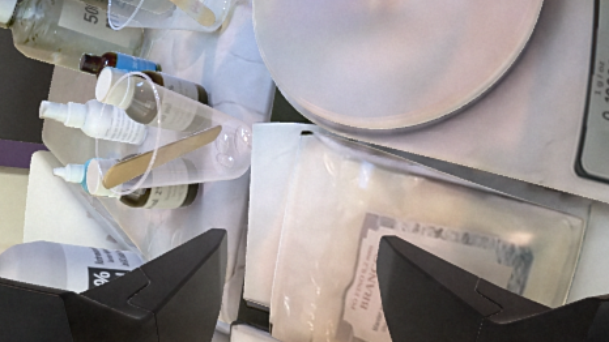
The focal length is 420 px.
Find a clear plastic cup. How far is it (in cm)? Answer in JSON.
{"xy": [164, 120], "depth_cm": 21.7}
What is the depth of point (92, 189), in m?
0.279
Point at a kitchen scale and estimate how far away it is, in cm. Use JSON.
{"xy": [591, 64], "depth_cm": 12.4}
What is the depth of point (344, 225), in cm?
19.4
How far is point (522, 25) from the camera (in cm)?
12.9
